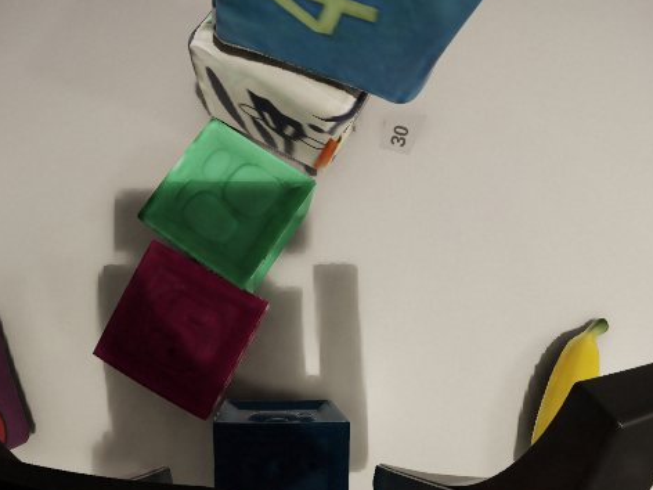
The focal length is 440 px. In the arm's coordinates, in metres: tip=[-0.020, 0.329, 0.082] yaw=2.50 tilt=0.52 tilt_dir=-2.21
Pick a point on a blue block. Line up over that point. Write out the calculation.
Blue block: at (300, 486)
Going straight down, the gripper lands at: (272, 462)
Offset right in the picture ≈ 0.012 m
Offset up in the picture ≈ -0.011 m
Picture right, in the arm's axes = (cos(yaw), sin(yaw)) = (cos(2.50), sin(2.50)) = (-0.801, 0.598)
Picture up, in the arm's axes = (-sin(yaw), cos(yaw)) = (-0.598, -0.801)
Move = offset right × picture right + offset up × picture up = 0.012 × (-0.801, 0.598) + (-0.011) × (-0.598, -0.801) = (-0.003, 0.016) m
Goal = tip + move = (-0.020, 0.329) + (-0.003, 0.016) = (-0.023, 0.345) m
Length of the move = √((-0.003)² + 0.016²) = 0.016 m
Lined up to begin with (within 0.02 m)? 0.016 < 0.02, so yes
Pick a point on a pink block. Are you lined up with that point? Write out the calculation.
Pink block: at (179, 325)
Going straight down, the gripper lands at: (272, 462)
Offset right in the picture ≈ -0.036 m
Offset up in the picture ≈ 0.057 m
Picture right, in the arm's axes = (cos(yaw), sin(yaw)) = (cos(2.50), sin(2.50)) = (-0.801, 0.598)
Picture up, in the arm's axes = (-sin(yaw), cos(yaw)) = (-0.598, -0.801)
Move = offset right × picture right + offset up × picture up = -0.036 × (-0.801, 0.598) + 0.057 × (-0.598, -0.801) = (-0.005, -0.067) m
Goal = tip + move = (-0.020, 0.329) + (-0.005, -0.067) = (-0.025, 0.262) m
Length of the move = √((-0.005)² + (-0.067)²) = 0.067 m
Lined up (within 0.02 m)? 0.067 ≥ 0.02, so no
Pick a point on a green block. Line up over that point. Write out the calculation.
Green block: at (231, 183)
Going straight down, the gripper lands at: (272, 462)
Offset right in the picture ≈ -0.016 m
Offset up in the picture ≈ 0.115 m
Picture right, in the arm's axes = (cos(yaw), sin(yaw)) = (cos(2.50), sin(2.50)) = (-0.801, 0.598)
Picture up, in the arm's axes = (-sin(yaw), cos(yaw)) = (-0.598, -0.801)
Move = offset right × picture right + offset up × picture up = -0.016 × (-0.801, 0.598) + 0.115 × (-0.598, -0.801) = (-0.056, -0.102) m
Goal = tip + move = (-0.020, 0.329) + (-0.056, -0.102) = (-0.076, 0.227) m
Length of the move = √((-0.056)² + (-0.102)²) = 0.116 m
Lined up to begin with (within 0.02 m)? 0.116 ≥ 0.02, so no
